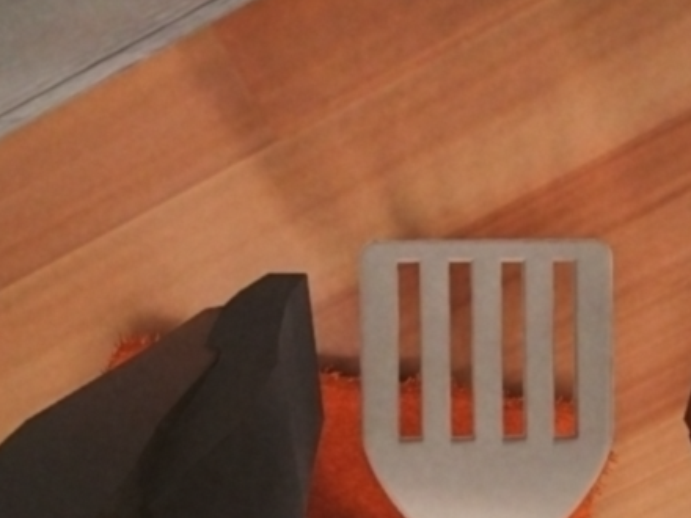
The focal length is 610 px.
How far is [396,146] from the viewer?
10.5 cm

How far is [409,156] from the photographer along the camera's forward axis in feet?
0.346

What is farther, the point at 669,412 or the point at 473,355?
the point at 669,412

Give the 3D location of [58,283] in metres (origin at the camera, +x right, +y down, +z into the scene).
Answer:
(-0.048, 0.004, 0.115)

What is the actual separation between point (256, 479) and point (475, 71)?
0.075 meters

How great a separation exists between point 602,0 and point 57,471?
9.9 cm

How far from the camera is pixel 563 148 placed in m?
0.104

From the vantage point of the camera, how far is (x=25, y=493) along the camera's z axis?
42 mm

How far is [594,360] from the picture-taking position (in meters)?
0.075

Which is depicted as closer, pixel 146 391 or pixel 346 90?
pixel 146 391

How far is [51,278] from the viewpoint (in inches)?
4.52

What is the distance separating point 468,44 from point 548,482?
7.0 centimetres

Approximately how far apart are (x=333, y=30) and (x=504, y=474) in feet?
0.238

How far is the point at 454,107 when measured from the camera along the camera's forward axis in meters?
0.103

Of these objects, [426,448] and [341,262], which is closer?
[426,448]

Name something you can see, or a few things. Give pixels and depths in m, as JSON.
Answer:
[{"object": "spatula", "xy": [431, 482], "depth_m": 0.077}]

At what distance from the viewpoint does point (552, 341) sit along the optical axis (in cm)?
7.6

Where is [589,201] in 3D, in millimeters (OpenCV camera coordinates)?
(45, -11, 106)
